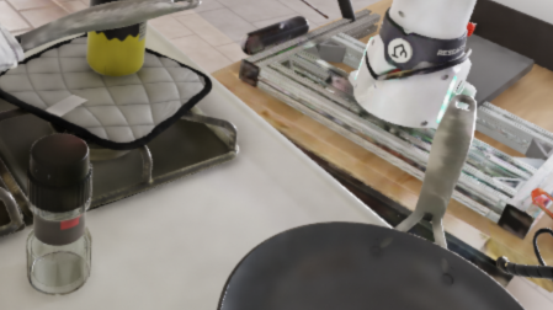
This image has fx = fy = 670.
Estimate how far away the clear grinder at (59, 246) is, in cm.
46.4
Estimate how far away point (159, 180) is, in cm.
60.4
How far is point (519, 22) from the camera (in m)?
1.357
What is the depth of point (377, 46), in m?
1.003
